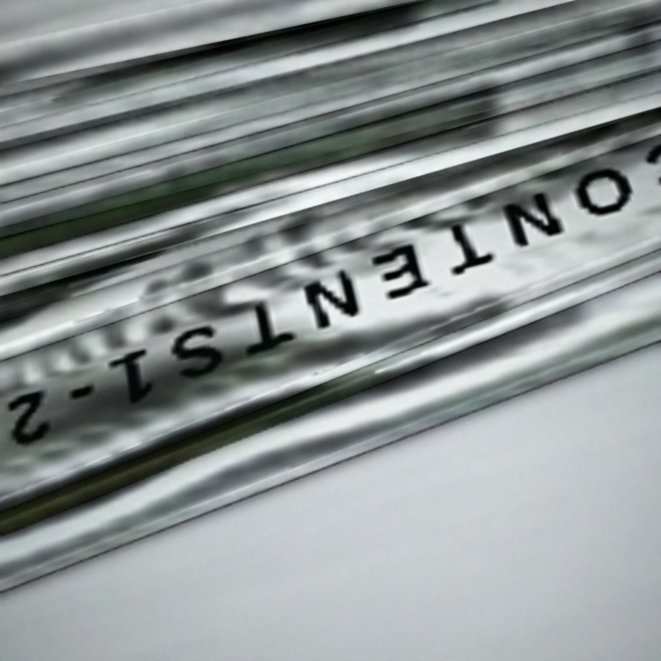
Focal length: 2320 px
> How far would I have to move to get from the point at [42, 134] to the point at [319, 283] in a straight line, in m? Number only.
0.07
> please estimate depth for the point at [305, 559]
Report lengths in m. Number only.
0.49
> Tell me how far into the scene the point at [299, 119] sits, measured from the camera. Report lengths in m. Number only.
0.50
> Could you estimate how far the point at [554, 186] is from the camera, in m? Number only.
0.54
